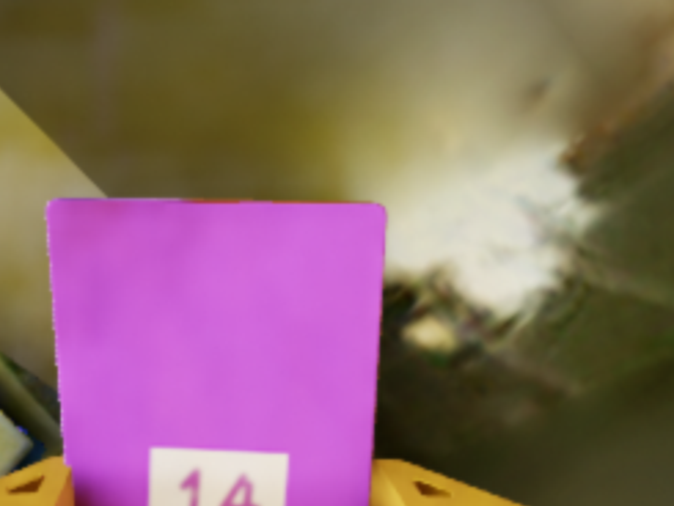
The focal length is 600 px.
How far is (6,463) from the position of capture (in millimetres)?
133

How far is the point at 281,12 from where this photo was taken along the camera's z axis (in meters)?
0.15

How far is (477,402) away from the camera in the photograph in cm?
18.5

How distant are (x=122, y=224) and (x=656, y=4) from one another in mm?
159

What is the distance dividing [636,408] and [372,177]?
105mm

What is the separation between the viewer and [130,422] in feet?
0.31

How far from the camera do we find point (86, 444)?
9.3 centimetres

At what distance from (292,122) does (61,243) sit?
0.270 ft

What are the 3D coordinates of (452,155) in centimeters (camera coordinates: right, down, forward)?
(2.8, -2.6, 17.0)

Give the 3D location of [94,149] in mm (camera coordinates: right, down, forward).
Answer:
(-62, -26, 141)

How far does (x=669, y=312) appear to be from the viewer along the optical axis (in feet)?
0.65

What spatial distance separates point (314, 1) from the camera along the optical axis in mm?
152

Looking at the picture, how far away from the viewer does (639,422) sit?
0.662 feet
